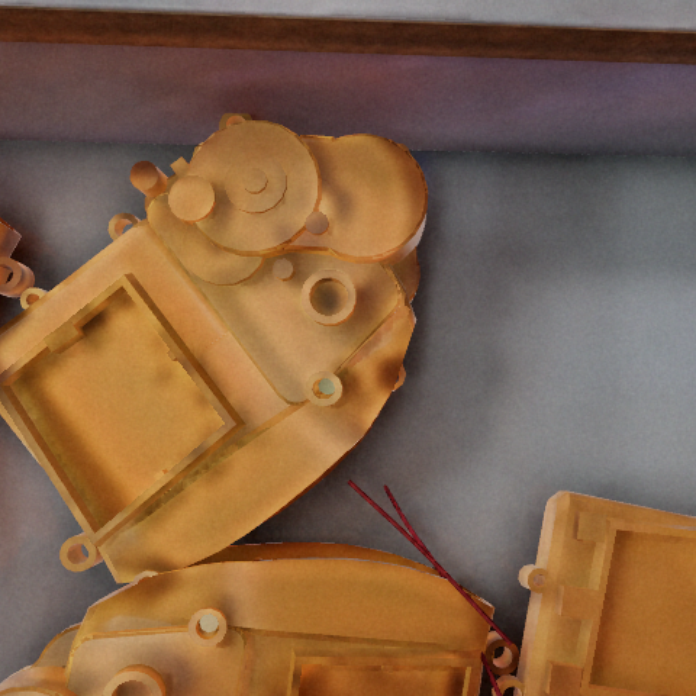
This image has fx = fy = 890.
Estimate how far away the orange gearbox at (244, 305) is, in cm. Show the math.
Physical span ~ 10.2 cm
Edge pixels: (69, 507), (390, 139)
Span in the image = sqrt((390 - 69)**2 + (507 - 139)**2) = 488 px
Depth = focal length * physical span / span in the image = 890 * 10.2 / 488 = 18.6 cm
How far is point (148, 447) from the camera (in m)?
0.187
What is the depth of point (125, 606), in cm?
17.9
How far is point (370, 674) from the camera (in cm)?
18.6
